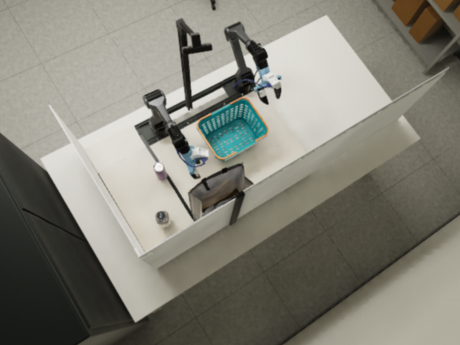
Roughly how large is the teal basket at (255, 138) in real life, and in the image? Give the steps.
Real size ≈ 34.7 cm
Edge pixels: (206, 143), (258, 113)
Size in the image = √((258 − 206)² + (143 − 113)²) = 60 px
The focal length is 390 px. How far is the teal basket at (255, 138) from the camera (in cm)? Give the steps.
Distance from the camera = focal length × real size / size in the image = 390 × 34.7 / 60 = 225.6 cm
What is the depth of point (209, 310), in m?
2.87
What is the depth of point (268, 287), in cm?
296.1
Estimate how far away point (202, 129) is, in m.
2.19
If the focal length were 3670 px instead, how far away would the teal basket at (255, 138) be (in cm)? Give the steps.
Distance from the camera = focal length × real size / size in the image = 3670 × 34.7 / 60 = 2122.5 cm
